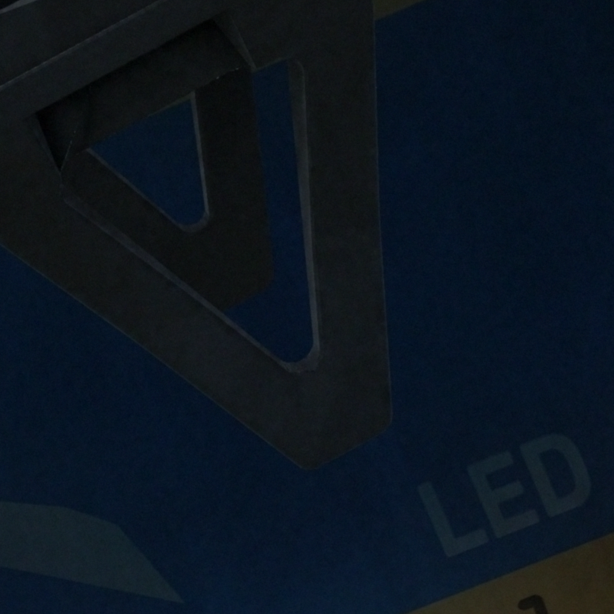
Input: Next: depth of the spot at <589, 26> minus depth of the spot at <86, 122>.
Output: 70.2 cm.
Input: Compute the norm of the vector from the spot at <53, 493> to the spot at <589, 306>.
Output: 21.9 cm.
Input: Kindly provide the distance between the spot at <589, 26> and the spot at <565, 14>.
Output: 1.0 cm.
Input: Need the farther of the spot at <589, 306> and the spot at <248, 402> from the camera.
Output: The spot at <589, 306>.
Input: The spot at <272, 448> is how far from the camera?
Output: 113.3 cm.
